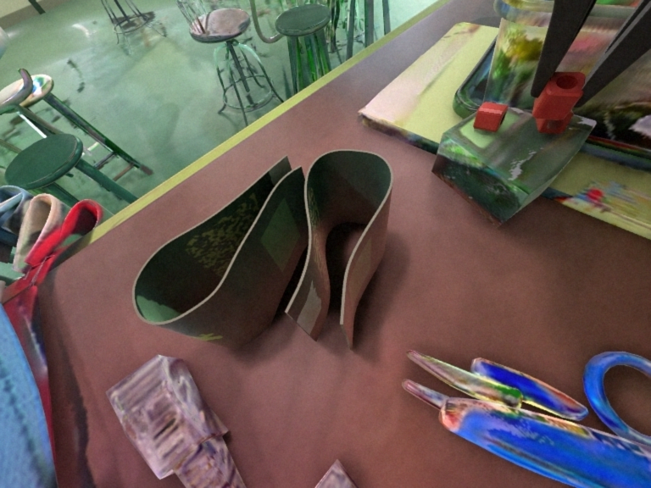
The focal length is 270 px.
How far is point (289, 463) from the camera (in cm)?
11.1
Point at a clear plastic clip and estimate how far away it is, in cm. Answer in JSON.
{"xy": [150, 408], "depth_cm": 10.7}
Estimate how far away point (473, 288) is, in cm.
13.5
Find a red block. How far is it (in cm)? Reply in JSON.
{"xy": [560, 93], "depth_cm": 9.3}
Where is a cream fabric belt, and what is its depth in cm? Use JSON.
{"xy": [37, 230], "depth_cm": 20.6}
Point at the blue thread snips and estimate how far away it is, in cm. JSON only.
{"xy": [497, 425], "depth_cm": 9.4}
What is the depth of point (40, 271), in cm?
17.9
